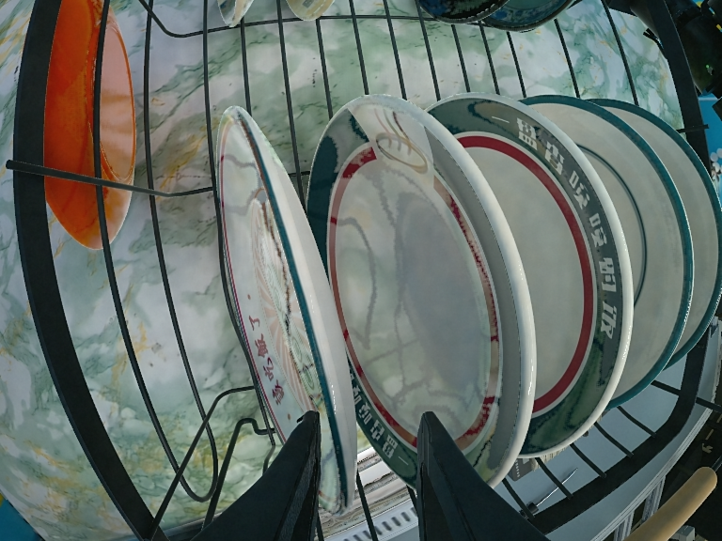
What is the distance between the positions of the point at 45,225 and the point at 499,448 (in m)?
0.153

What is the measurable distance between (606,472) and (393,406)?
13.7 cm

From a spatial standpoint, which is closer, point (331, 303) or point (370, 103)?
point (331, 303)

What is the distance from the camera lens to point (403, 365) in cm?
15.7

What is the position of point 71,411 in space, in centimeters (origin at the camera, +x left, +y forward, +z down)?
(8.7, 7.2, 4.3)

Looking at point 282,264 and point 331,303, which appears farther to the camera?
point 282,264

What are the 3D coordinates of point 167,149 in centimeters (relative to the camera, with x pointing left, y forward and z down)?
(13.6, 20.6, -8.5)

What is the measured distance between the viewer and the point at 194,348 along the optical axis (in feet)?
0.743

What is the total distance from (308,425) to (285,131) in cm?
19.9

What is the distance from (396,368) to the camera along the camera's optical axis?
16.6 centimetres

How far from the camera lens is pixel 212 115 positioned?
21.0 centimetres

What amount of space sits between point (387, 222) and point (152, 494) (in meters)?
0.317

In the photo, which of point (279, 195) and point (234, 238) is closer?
point (279, 195)

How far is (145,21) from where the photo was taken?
0.184 meters

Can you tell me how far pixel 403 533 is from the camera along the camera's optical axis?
0.287 m

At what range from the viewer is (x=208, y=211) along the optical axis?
0.218 metres

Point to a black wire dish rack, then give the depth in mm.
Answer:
(32, 120), 64 mm

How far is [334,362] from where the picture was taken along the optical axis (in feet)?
0.227
